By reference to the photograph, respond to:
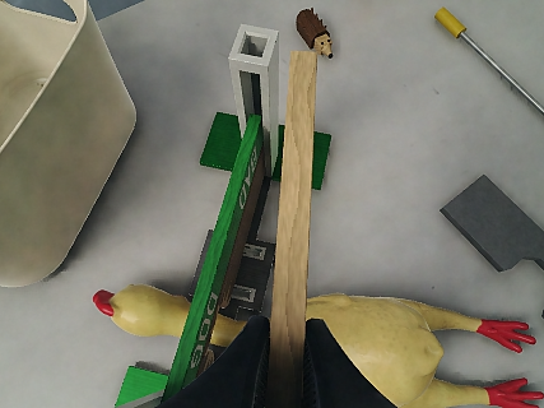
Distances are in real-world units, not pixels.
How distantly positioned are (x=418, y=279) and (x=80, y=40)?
13.78 inches

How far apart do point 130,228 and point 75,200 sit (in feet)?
0.186

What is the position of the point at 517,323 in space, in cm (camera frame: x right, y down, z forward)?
(21.9, 10.6, 32.0)

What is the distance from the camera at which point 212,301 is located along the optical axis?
0.839ft

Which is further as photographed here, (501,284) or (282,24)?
(282,24)

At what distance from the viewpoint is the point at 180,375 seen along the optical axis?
226mm

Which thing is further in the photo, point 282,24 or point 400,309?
point 282,24

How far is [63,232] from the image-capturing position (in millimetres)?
334

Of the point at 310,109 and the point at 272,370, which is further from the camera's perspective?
the point at 310,109

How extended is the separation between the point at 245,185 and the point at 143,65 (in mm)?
258

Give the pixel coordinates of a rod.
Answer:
[458,32]

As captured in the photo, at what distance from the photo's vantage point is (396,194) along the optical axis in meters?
0.382

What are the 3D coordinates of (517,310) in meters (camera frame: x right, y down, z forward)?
(0.231, 0.100, 0.338)

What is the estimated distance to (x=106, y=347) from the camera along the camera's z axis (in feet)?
1.090

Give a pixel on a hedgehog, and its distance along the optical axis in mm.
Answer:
(303, 22), 445 mm

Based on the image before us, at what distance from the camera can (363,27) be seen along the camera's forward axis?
0.466m

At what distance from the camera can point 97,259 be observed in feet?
1.185

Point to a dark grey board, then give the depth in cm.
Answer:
(505, 227), 35.6 cm

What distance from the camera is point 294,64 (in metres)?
0.134

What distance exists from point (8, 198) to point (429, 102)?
41.6 centimetres
